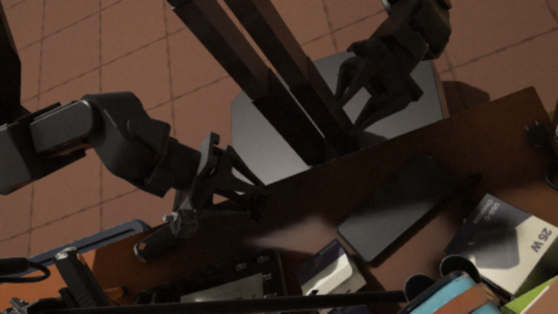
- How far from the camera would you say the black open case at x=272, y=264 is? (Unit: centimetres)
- The black open case at x=272, y=264 sits about 89.1 centimetres away.
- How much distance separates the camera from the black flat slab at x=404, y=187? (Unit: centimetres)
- It's roughly 86.7 centimetres from the lens.
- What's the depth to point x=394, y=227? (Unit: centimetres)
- 84.8 centimetres, roughly.
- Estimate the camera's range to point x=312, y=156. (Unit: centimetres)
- Its depth is about 163.0 centimetres.
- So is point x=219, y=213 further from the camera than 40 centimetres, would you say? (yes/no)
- yes
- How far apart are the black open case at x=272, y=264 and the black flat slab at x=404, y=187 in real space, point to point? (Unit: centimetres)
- ~21.8 centimetres
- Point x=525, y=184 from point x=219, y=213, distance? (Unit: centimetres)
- They're about 40.2 centimetres apart.
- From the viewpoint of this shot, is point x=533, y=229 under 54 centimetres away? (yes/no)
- no
